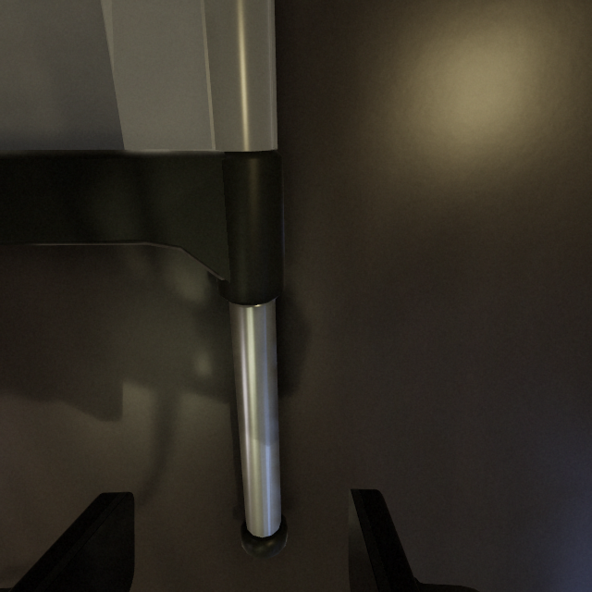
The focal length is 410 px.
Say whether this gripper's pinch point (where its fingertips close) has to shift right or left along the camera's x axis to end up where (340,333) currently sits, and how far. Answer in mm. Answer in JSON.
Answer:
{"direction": "right", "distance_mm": 27}

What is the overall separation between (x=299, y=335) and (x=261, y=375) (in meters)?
0.02

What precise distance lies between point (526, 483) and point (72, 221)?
0.18 m

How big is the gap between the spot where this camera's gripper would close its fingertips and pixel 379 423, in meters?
0.07

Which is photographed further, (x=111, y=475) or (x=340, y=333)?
(x=111, y=475)

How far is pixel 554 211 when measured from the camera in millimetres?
120

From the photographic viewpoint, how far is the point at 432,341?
0.14 m

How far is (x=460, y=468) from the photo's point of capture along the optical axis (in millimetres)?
160

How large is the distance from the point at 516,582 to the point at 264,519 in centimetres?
12.9

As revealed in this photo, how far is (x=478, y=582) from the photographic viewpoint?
0.19 metres

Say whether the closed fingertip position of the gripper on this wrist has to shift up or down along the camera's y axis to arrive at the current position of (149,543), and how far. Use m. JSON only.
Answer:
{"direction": "down", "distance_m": 0.053}

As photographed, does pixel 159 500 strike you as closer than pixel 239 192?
No

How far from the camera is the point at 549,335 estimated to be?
0.447 ft

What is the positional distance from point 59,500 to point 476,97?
8.09 inches

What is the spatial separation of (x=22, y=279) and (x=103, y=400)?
0.05 meters

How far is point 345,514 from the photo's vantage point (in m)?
0.17

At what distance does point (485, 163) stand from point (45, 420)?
0.17 meters

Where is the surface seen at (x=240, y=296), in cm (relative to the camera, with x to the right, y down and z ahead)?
(-1.5, 0.0, 11.0)

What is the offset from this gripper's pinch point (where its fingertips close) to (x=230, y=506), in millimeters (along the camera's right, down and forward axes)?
(-14, 32, 73)

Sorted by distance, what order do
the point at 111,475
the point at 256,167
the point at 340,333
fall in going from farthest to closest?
the point at 111,475 → the point at 340,333 → the point at 256,167

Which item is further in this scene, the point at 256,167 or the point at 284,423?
the point at 284,423

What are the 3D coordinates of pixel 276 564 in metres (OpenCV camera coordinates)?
(-0.009, 0.119, 0.183)

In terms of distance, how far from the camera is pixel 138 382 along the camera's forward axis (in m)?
0.14

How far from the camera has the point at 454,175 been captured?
0.12m

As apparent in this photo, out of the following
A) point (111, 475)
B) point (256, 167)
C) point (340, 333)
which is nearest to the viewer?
point (256, 167)

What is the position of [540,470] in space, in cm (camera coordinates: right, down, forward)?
(9.5, 6.8, 16.0)

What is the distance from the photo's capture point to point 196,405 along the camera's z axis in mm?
148
